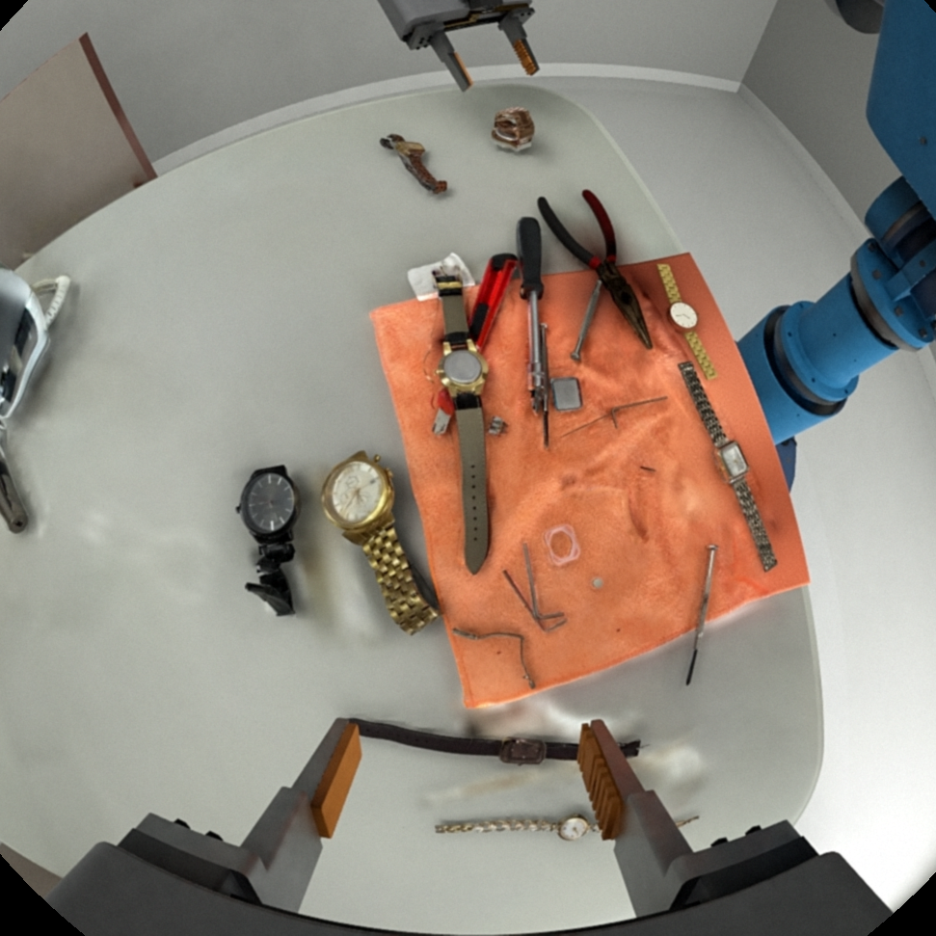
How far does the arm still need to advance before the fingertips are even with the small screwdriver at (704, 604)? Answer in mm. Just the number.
138
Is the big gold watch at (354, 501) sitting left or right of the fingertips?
left
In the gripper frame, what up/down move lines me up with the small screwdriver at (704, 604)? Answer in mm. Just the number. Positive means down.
14
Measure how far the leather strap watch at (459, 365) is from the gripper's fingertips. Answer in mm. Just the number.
218
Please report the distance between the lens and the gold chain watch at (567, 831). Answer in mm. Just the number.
207
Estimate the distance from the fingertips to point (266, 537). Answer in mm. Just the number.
196
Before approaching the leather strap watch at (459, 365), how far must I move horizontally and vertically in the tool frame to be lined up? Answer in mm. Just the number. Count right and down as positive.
-9, -144
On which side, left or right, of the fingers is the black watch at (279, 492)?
left
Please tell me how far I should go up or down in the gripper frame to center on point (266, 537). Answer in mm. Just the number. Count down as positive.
-33
